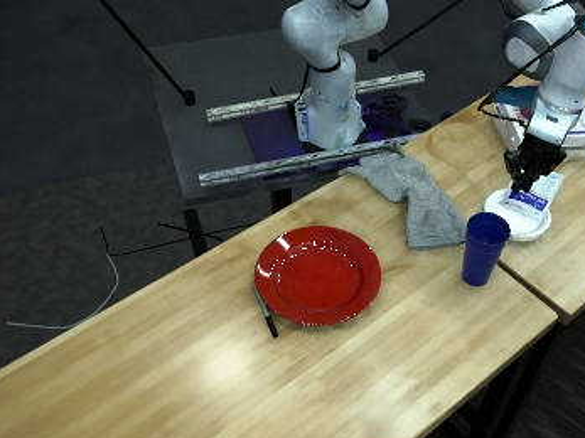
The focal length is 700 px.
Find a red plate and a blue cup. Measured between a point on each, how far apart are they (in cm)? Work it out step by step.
Red plate: pixel (287, 283), depth ≈ 144.9 cm
Blue cup: pixel (479, 248), depth ≈ 137.8 cm
Offset in the image plane ≈ 39.3 cm
Depth offset = 144.9 - 137.8 = 7.1 cm
Distance = √(offset in the image plane² + depth offset²) = √(39.3² + 7.1²) = 39.9 cm
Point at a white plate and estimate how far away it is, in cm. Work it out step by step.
Pixel: (523, 229)
Edges: (484, 202), (546, 232)
Size in pixels = √((546 - 484)² + (232 - 202)²) = 69 px
Physical size ≈ 15.5 cm
Distance = focal length · physical size / size in pixels = 700 · 15.5 / 69 = 157.2 cm
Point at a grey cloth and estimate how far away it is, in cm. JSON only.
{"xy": [412, 182], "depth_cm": 163.0}
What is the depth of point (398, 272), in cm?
149.6
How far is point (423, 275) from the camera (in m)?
1.497
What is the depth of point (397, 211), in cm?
160.1
